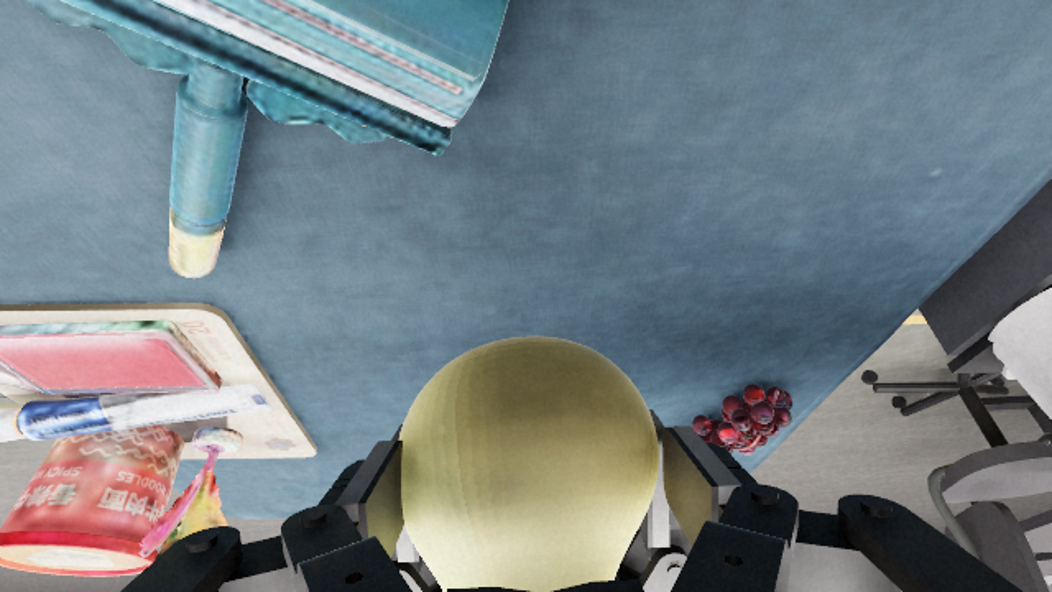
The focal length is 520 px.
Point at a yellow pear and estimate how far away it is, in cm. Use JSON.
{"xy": [536, 508], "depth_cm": 12.2}
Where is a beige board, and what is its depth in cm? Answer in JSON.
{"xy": [281, 430], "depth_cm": 49.5}
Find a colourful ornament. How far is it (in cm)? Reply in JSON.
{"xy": [206, 497], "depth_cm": 46.2}
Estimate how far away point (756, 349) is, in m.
0.43
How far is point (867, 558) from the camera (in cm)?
9.3
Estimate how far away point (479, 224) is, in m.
0.30
